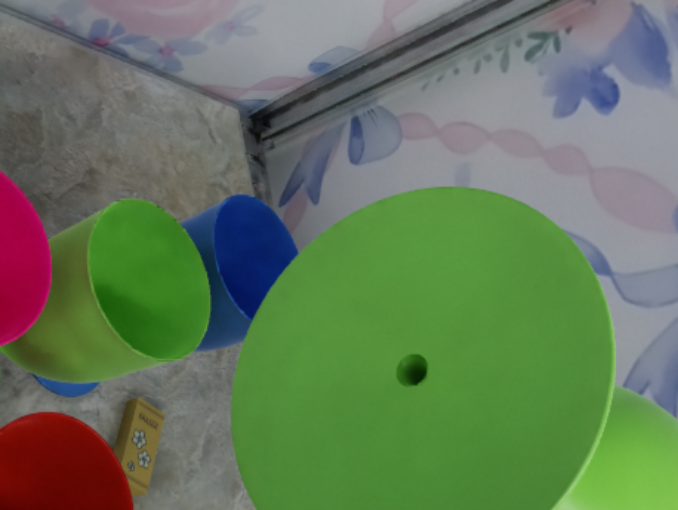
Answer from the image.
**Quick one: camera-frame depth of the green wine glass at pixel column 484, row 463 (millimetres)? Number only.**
158

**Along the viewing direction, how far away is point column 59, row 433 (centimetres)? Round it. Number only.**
40

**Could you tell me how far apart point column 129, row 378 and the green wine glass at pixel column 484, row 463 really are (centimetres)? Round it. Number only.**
53

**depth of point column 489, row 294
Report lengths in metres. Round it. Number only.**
0.17

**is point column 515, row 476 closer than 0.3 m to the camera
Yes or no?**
yes

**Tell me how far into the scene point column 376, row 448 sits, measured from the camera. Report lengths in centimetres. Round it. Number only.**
17

